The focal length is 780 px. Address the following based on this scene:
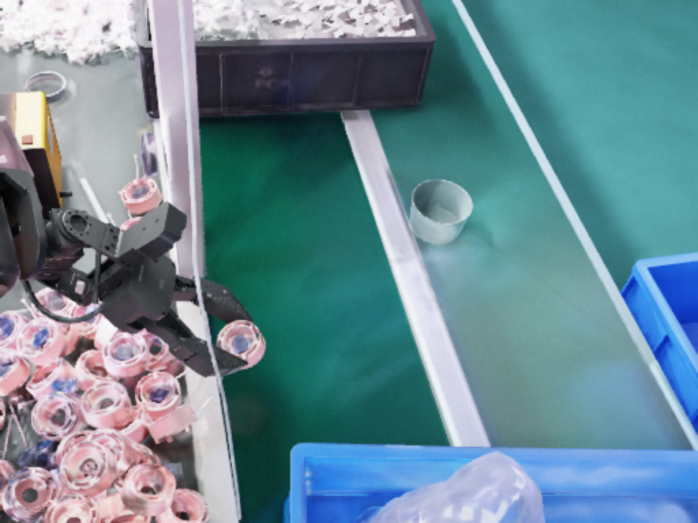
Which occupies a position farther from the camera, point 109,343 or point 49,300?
point 49,300

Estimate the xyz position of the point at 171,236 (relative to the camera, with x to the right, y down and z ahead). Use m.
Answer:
(-0.180, -0.026, 0.794)

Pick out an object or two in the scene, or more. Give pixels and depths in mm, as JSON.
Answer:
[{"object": "pink round housing", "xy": [152, 471], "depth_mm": 875}, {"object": "black crate", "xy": [322, 61], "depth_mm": 1306}]

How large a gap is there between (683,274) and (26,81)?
112.2 centimetres

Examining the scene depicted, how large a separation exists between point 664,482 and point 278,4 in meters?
0.95

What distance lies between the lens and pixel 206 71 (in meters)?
1.28

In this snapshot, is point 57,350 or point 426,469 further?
point 57,350

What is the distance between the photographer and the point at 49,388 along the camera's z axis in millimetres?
946

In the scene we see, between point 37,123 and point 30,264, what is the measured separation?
36.3 cm

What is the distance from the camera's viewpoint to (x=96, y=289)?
0.86m

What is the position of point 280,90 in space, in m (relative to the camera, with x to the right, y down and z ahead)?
(-0.118, -0.292, 1.337)

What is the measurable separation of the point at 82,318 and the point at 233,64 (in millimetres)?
580

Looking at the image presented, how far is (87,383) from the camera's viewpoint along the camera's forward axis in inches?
37.93

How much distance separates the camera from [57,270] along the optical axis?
33.40 inches

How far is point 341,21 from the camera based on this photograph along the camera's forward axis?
52.43 inches

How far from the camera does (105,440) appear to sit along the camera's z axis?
908 mm

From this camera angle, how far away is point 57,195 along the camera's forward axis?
1140mm

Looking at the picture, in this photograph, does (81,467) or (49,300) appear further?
(49,300)
